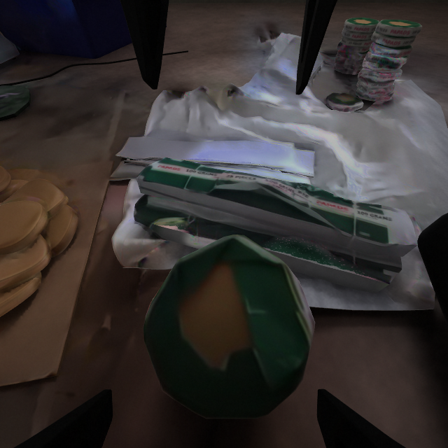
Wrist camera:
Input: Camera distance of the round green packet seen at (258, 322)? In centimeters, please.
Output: 12.0 cm
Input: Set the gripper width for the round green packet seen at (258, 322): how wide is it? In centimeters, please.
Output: 9.0 cm
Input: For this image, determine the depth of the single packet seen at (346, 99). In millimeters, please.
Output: 568 mm
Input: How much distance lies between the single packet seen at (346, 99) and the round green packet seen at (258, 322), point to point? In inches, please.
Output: 26.4 in
